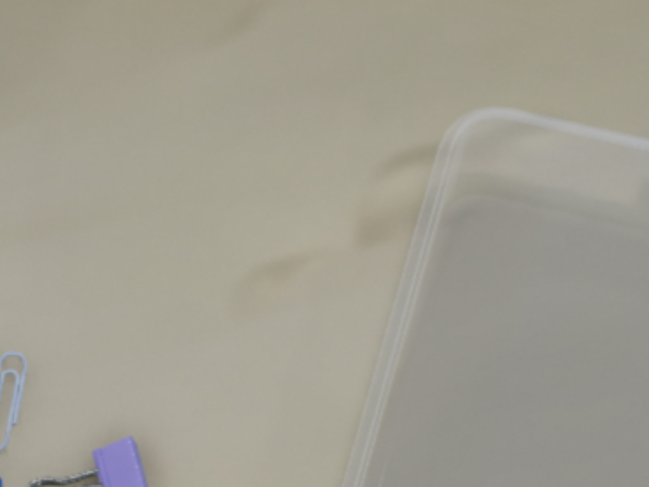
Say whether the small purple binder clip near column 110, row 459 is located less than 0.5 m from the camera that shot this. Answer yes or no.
no
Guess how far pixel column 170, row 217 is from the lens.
about 1.30 m
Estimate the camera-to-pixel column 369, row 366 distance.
about 1.28 m
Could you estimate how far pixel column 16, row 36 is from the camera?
about 1.32 m
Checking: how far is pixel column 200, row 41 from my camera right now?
about 1.32 m
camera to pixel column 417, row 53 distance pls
about 1.32 m
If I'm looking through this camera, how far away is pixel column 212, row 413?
about 1.27 m
